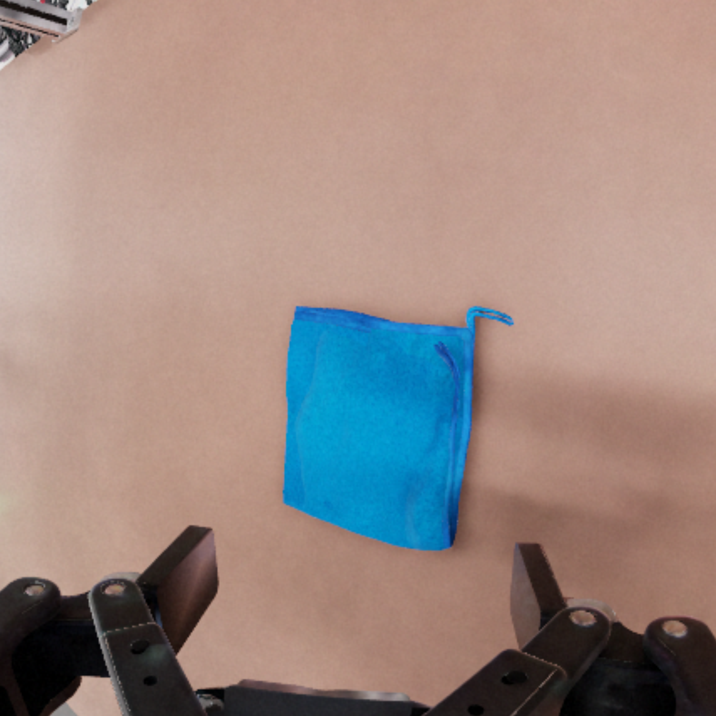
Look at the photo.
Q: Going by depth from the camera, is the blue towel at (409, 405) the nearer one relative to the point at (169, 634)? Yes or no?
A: no
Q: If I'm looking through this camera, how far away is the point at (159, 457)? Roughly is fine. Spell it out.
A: fifty-three centimetres
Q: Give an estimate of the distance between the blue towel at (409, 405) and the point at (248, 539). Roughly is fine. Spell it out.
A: twenty-one centimetres
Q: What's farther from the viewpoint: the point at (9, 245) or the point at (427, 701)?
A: the point at (9, 245)
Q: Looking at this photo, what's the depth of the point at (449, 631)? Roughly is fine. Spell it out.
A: thirty-five centimetres
